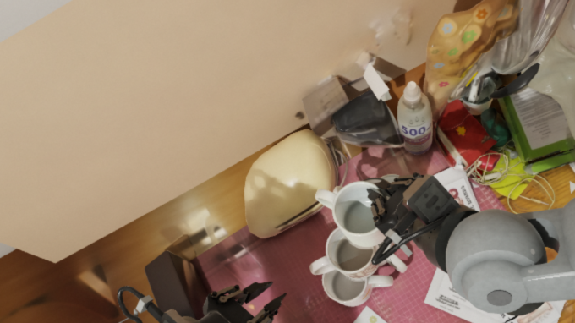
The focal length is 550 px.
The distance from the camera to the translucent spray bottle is 0.999 m.
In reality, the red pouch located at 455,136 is 0.111 m wide.
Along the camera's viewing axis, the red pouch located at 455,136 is 1.087 m out.
